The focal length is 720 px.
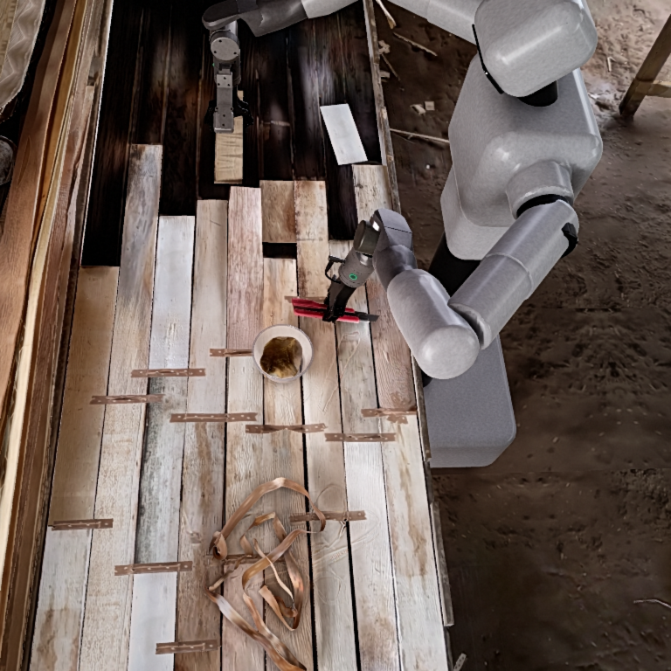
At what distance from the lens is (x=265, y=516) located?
129.2 cm

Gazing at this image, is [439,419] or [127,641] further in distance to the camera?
[439,419]

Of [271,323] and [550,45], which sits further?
[271,323]

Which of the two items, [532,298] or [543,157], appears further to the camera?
[532,298]

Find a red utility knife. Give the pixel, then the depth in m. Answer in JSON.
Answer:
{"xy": [313, 306], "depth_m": 1.479}

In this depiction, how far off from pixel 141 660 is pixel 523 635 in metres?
1.291

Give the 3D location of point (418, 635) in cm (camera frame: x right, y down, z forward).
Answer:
(14.1, 51.3, 123.5)

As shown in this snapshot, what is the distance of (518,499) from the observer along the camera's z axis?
2.255 metres

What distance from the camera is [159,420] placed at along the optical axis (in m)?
1.366

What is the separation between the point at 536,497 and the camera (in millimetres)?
2263

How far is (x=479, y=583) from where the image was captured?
212.6 centimetres

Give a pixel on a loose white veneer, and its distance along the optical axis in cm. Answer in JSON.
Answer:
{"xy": [338, 120], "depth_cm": 178.9}

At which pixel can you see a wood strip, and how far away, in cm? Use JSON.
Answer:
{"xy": [245, 242], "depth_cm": 157.2}

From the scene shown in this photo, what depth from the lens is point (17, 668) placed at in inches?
44.71

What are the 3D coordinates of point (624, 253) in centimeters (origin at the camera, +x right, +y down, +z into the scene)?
(109.7, -31.0, 274.3)

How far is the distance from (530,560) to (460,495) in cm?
27.8

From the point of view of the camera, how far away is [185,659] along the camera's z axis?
118.0 centimetres

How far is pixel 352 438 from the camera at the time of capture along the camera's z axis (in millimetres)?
1394

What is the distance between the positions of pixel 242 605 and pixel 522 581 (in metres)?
1.187

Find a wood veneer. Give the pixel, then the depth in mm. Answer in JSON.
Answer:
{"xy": [280, 227], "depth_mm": 1615}

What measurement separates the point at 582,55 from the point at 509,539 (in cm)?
156.0
